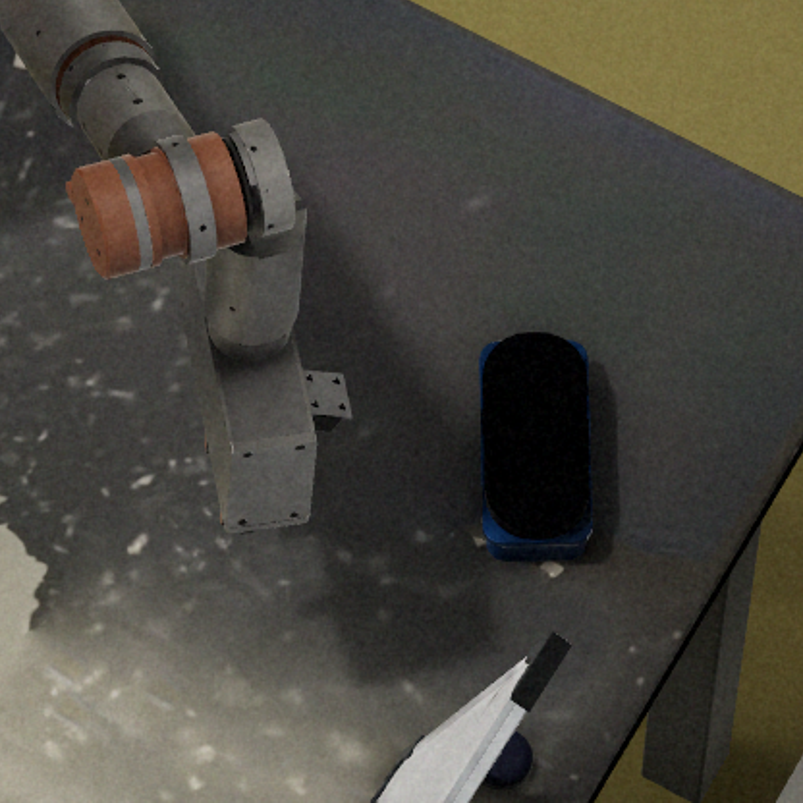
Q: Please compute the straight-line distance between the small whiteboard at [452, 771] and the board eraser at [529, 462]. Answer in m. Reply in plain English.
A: Just about 0.32m.
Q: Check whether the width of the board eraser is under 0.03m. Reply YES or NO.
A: NO.
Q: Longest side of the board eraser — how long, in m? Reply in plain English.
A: Approximately 0.13m.
